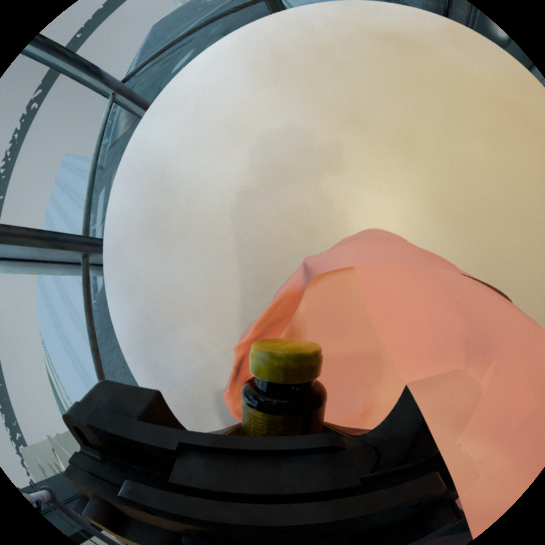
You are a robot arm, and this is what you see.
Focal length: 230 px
* **lens-to-spot at x=245, y=77 distance:** 27.3cm.
* **lens-to-spot at x=208, y=22 distance:** 54.0cm.
* **lens-to-spot at x=257, y=385 distance:** 11.2cm.
* **lens-to-spot at x=419, y=240 distance:** 18.9cm.
* **lens-to-spot at x=257, y=139 distance:** 25.7cm.
* **lens-to-spot at x=275, y=415 distance:** 9.5cm.
